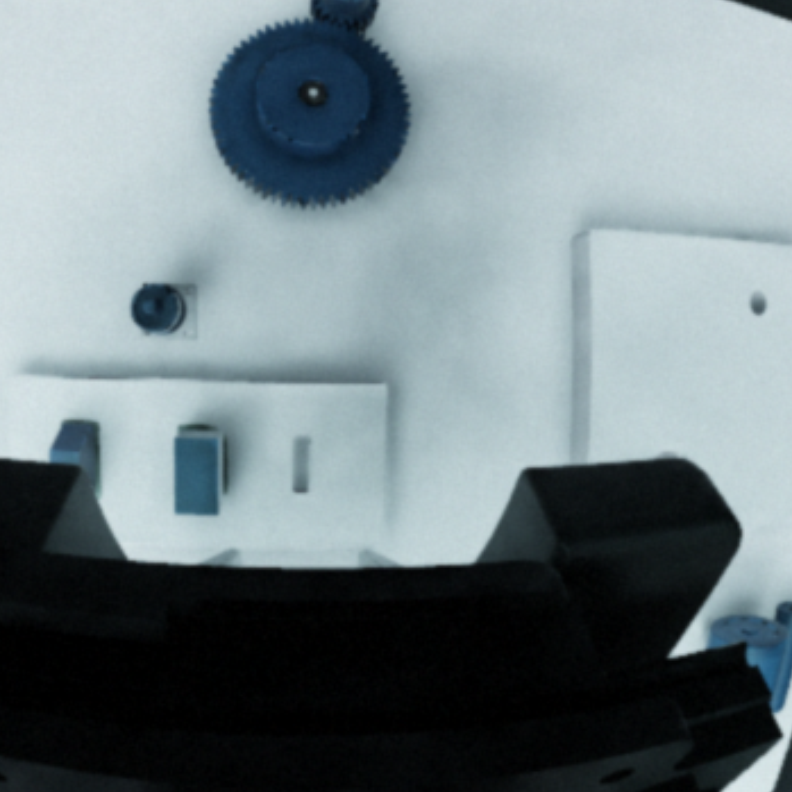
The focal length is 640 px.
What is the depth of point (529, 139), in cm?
20.2
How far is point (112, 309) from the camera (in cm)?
19.0
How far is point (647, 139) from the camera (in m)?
0.21
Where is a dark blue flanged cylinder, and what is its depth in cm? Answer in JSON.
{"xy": [153, 312], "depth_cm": 15.8}
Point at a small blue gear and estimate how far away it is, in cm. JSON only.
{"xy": [341, 1], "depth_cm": 18.1}
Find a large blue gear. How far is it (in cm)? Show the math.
Pixel: (350, 162)
Endpoints: (211, 114), (410, 114)
Size in the image = 410 - 211 = 199 px
Actual size ≈ 6.1 cm
Distance = focal length * actual size / size in the image = 640 * 6.1 / 199 = 19.6 cm
